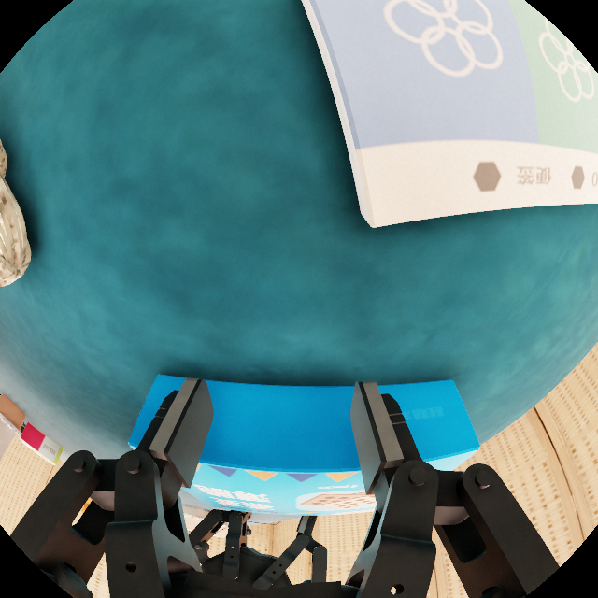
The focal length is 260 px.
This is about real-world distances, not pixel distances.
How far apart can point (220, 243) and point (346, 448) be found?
0.094m

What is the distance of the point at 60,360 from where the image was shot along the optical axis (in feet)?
0.425

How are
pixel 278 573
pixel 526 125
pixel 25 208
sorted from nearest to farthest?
1. pixel 526 125
2. pixel 25 208
3. pixel 278 573

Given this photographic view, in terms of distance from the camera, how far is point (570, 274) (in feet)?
0.271

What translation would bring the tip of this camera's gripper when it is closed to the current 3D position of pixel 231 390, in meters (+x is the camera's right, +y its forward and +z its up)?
(-0.026, 0.027, -0.005)

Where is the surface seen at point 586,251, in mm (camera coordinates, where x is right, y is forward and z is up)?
(154, 74, 25)

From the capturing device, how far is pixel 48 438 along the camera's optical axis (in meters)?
0.312

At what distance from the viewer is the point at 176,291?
0.094 metres

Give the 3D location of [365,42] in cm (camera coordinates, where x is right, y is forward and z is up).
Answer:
(1.5, 3.7, 5.9)

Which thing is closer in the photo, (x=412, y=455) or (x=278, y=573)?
(x=412, y=455)

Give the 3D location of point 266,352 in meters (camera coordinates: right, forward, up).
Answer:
(-0.014, 0.111, -0.024)

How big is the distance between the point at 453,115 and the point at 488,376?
146 mm

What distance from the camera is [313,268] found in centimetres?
8.8

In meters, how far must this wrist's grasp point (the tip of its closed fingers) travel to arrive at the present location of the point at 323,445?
0.028

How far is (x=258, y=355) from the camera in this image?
11.2 centimetres

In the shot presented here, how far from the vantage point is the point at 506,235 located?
76 millimetres

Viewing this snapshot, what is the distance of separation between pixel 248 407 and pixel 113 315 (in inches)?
3.11

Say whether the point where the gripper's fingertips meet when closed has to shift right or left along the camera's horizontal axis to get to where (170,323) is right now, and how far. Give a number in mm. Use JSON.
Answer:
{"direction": "left", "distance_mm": 49}

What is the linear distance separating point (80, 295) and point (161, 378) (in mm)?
61

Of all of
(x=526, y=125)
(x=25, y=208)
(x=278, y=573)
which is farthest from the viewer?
(x=278, y=573)

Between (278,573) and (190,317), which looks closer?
(190,317)

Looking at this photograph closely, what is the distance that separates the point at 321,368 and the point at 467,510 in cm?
8.6

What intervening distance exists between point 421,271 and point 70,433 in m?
0.462

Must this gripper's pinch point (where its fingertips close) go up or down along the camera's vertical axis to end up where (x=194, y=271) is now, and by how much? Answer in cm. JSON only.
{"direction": "up", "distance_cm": 5.0}

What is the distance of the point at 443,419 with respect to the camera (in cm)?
10.2

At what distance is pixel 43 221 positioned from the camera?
73mm

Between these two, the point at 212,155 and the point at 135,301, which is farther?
the point at 135,301
